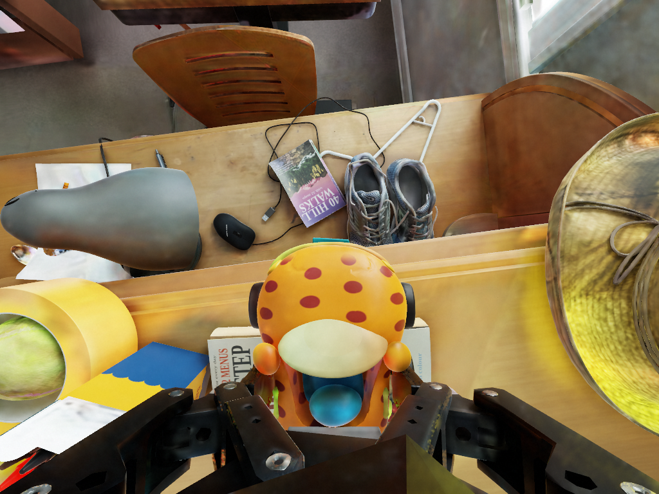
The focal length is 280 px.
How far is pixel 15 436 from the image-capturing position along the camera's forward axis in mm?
130

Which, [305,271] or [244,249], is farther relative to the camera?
[244,249]

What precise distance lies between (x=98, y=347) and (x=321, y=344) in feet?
0.602

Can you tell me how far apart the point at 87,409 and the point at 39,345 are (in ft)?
0.252

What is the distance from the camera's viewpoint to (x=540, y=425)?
0.082 meters

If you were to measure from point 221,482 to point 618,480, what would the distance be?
0.289 feet

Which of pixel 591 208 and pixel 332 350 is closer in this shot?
pixel 332 350

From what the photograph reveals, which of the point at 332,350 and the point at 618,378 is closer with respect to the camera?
the point at 332,350

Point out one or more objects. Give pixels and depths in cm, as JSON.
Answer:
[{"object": "grey sneaker", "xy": [365, 173], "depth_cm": 62.2}, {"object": "purple paperback book", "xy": [300, 163], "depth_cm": 62.5}, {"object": "dark grey desk lamp", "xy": [166, 221], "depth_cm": 29.0}, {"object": "black computer mouse", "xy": [244, 233], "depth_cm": 63.1}]

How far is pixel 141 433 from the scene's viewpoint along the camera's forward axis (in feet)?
0.269

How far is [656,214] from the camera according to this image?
225mm

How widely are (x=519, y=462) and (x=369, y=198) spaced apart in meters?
0.487

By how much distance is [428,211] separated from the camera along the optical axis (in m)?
0.561

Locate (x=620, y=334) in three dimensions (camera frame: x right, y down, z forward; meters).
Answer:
(0.227, 0.068, 0.216)

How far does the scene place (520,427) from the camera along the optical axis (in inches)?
3.34

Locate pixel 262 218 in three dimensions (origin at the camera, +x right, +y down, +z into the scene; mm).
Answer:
(-155, -67, 647)

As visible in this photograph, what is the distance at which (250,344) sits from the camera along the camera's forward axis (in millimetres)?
219

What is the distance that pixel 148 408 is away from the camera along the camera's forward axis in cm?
9.2
